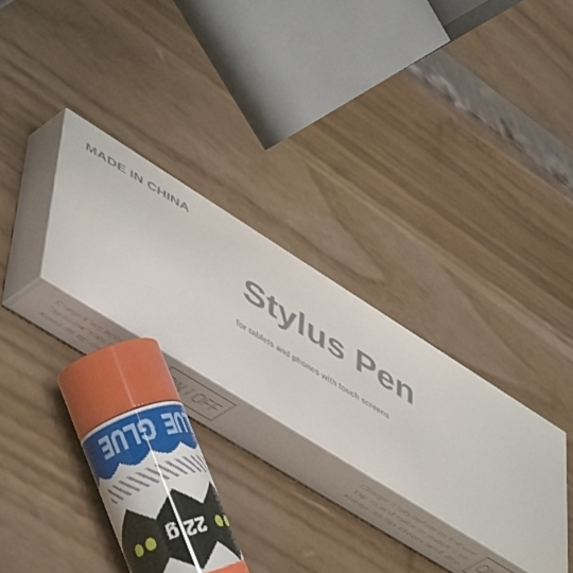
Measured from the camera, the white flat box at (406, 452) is 72cm away.
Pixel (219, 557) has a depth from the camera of 63cm.
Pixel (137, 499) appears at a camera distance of 64cm.
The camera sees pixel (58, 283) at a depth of 65cm.
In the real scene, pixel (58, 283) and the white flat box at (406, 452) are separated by 12cm, point to point.
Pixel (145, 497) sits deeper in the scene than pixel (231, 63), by 35cm.
